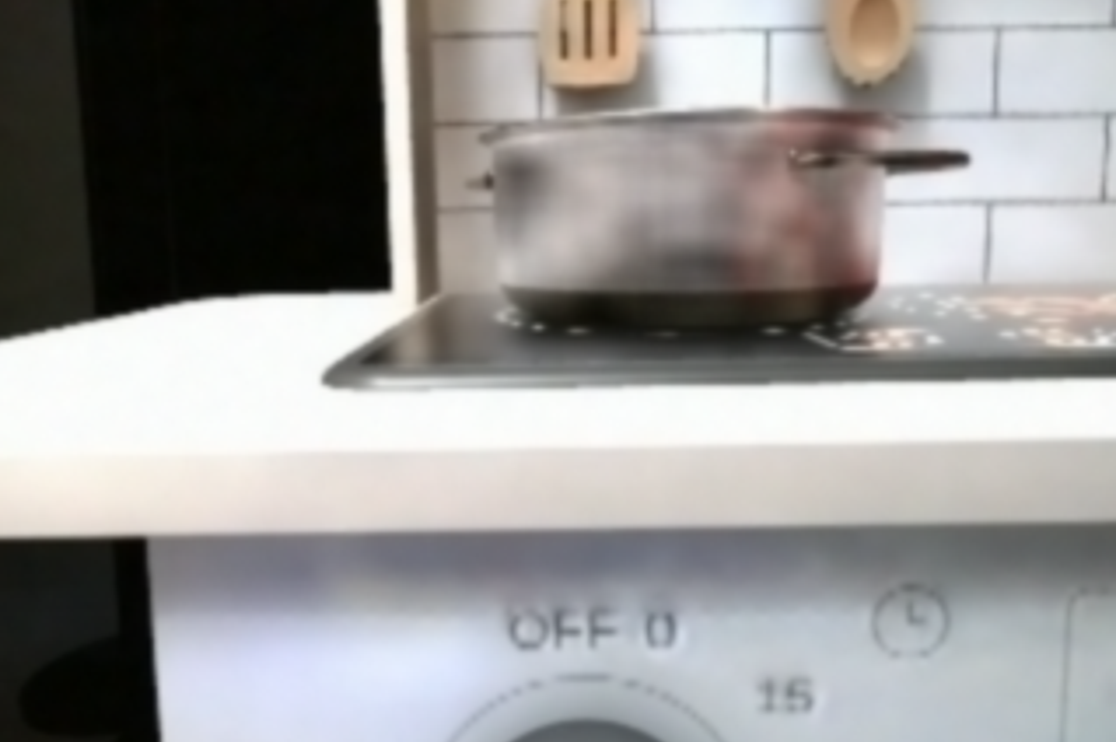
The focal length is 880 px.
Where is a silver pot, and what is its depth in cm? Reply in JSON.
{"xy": [788, 232], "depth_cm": 21.1}
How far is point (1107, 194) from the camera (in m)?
0.385
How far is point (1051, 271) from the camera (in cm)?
38.9
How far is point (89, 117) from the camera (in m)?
1.065
